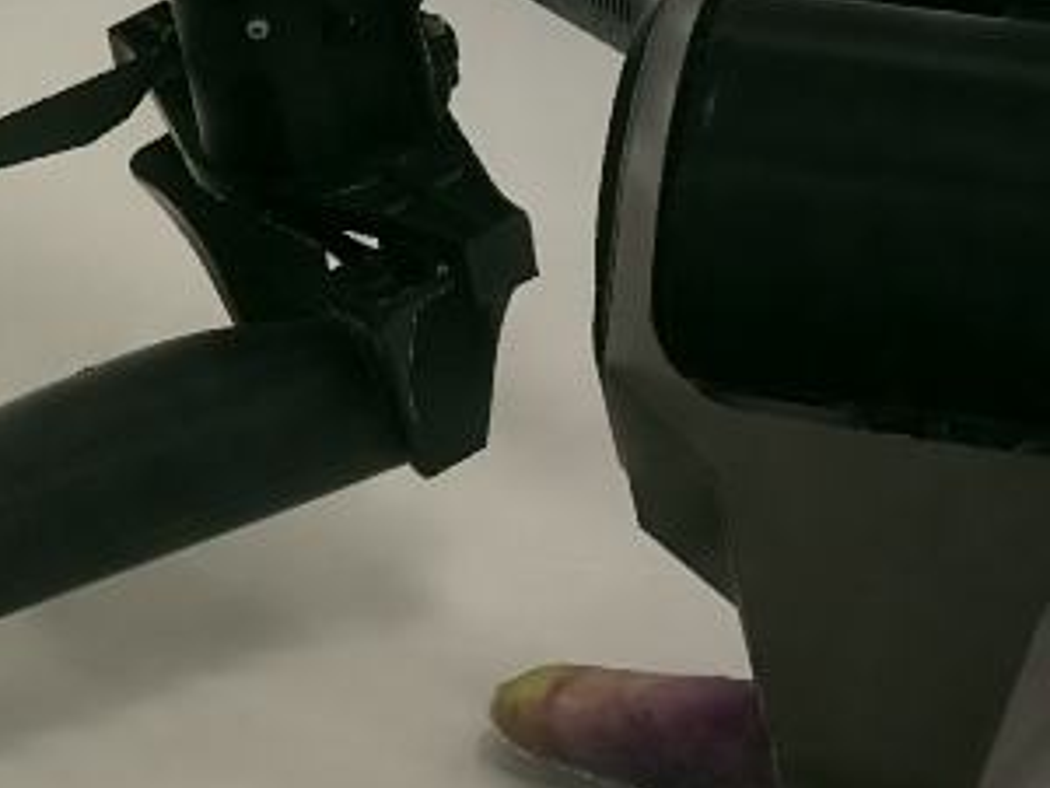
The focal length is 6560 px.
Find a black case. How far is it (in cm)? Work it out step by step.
Position in the image: (239, 422)
Edges: (59, 380), (131, 570)
Size in the image = √((131 − 59)² + (570 − 380)²) = 203 px
True size ≈ 5.5 cm
Distance from the camera = focal length × true size / size in the image = 6560 × 5.5 / 203 = 177.7 cm
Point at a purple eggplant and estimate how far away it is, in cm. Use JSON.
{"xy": [684, 768], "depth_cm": 166.8}
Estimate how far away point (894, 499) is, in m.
0.959
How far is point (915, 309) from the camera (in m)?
0.953
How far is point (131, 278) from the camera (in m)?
1.986
